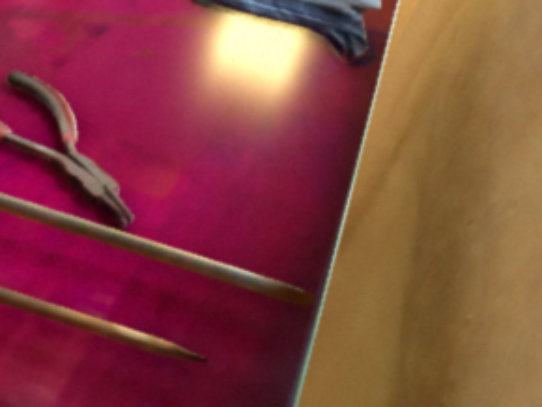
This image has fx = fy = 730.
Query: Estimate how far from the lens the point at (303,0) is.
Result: 21 in
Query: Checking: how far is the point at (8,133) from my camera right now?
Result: 14 in
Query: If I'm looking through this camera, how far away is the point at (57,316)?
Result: 11 in
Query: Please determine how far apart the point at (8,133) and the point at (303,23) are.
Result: 10 in
